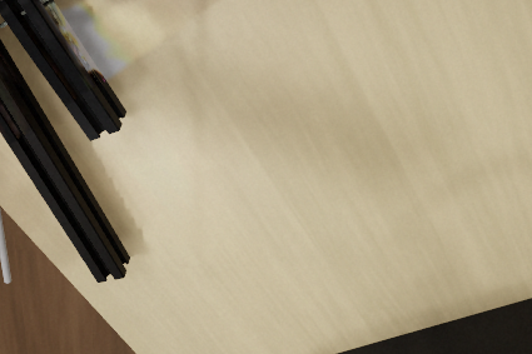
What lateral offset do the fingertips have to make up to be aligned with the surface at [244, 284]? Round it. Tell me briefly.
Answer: Should be 3 cm left.
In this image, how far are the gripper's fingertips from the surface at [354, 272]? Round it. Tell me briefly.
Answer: Looks like 43 cm.
